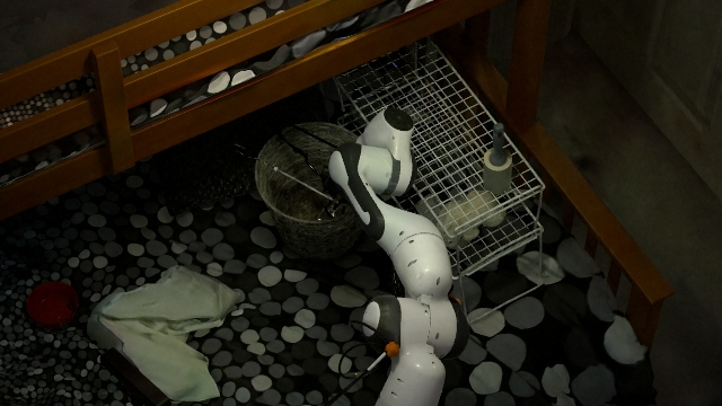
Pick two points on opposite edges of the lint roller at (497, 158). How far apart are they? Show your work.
Actual size ≈ 6.1 cm
Edges: (484, 158), (511, 158)
Size in pixels = 511 - 484 = 27 px
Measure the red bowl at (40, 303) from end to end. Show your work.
Actual size ≈ 11.5 cm
Edges: (36, 321), (70, 286)
Size in pixels = sqrt((70 - 36)^2 + (321 - 286)^2) = 49 px
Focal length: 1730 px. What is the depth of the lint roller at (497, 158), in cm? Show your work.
Depth = focal length * actual size / size in pixels = 1730 * 6.1 / 27 = 390.9 cm
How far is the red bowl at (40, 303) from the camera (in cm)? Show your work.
Depth = focal length * actual size / size in pixels = 1730 * 11.5 / 49 = 406.0 cm
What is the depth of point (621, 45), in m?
5.382
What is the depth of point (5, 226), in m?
4.237
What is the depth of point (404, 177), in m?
3.575
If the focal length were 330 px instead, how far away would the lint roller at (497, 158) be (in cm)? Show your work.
Depth = focal length * actual size / size in pixels = 330 * 6.1 / 27 = 74.6 cm
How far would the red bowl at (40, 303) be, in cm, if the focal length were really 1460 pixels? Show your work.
Depth = focal length * actual size / size in pixels = 1460 * 11.5 / 49 = 342.7 cm
